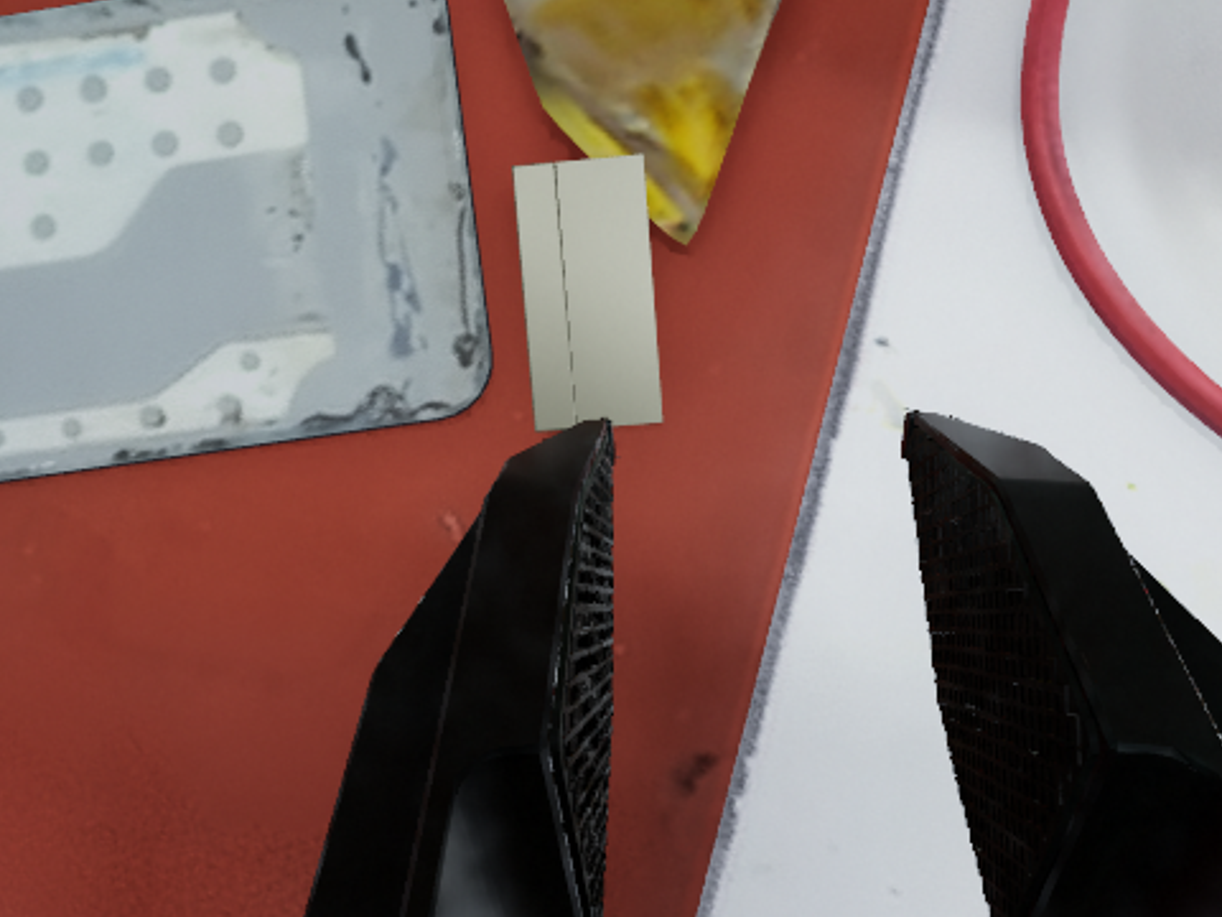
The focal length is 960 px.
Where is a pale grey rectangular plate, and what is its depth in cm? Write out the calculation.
Pixel: (571, 225)
Opposite edges: (524, 298), (654, 288)
Span in pixels = √((654 - 524)² + (298 - 288)²) = 130 px
Actual span ≈ 1.9 cm
Distance from the camera = focal length · actual span / span in pixels = 960 · 1.9 / 130 = 14.0 cm
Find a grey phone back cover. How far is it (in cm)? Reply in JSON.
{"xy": [24, 243], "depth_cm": 15.1}
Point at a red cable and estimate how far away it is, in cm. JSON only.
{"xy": [1055, 194], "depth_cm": 14.3}
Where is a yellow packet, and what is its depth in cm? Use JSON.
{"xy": [675, 57], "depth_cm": 14.2}
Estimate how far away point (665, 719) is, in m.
0.145
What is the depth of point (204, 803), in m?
0.148
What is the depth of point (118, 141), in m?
0.151
